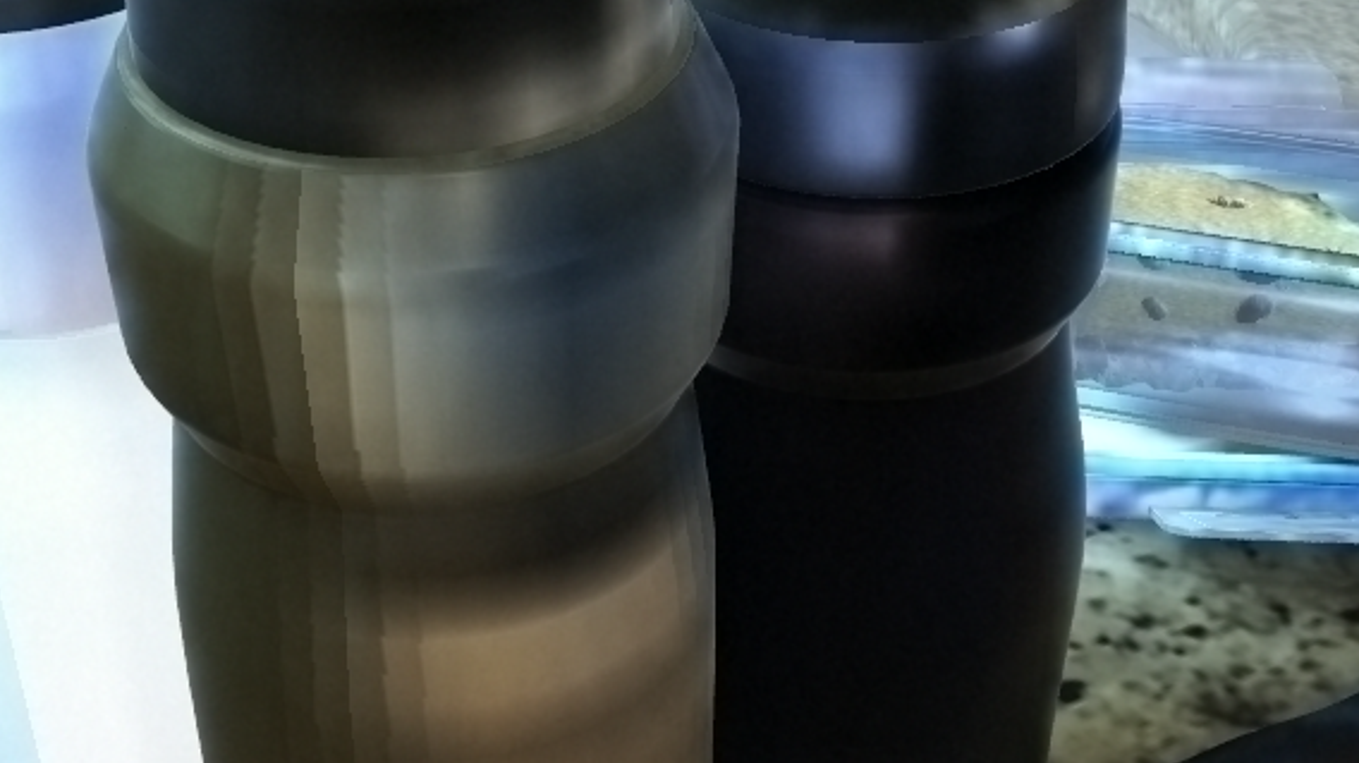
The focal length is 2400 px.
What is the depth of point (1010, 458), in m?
0.339
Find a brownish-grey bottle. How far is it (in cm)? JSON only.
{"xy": [419, 541], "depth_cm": 27.3}
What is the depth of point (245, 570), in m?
0.284
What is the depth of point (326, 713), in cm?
28.8
